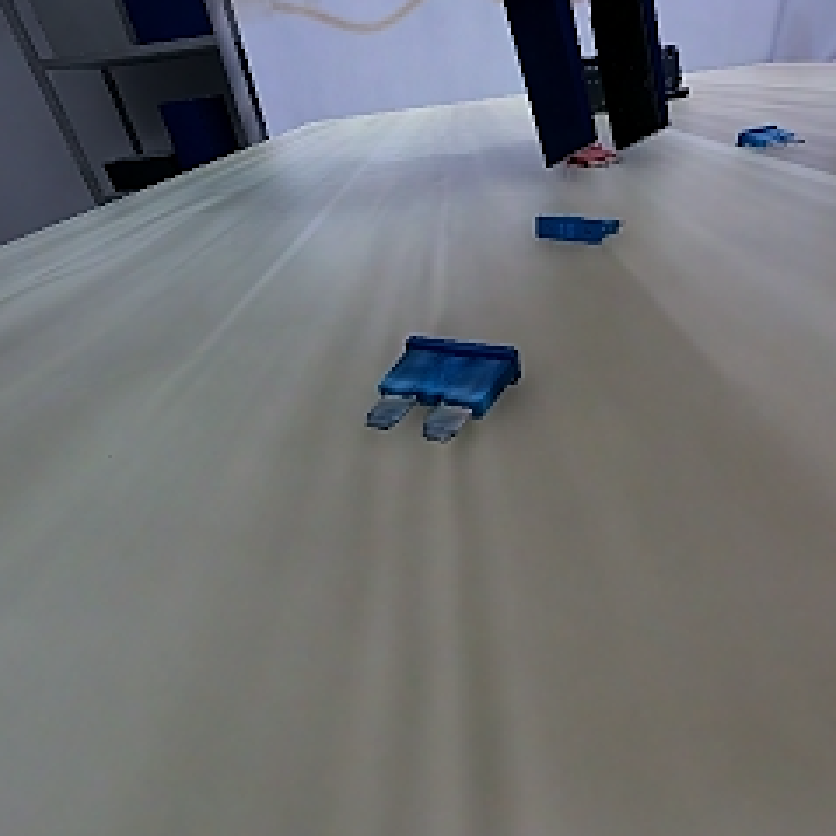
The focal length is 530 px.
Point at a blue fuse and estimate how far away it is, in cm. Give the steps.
Location: (463, 390)
Edges: (381, 383), (499, 398)
Span in the image = sqrt((499 - 381)**2 + (398 - 383)**2) = 119 px
Actual span ~ 1.8 cm
Depth = focal length * actual span / span in the image = 530 * 1.8 / 119 = 8.0 cm
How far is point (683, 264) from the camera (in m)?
0.114
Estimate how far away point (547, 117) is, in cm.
20.6
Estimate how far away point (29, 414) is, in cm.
8.9
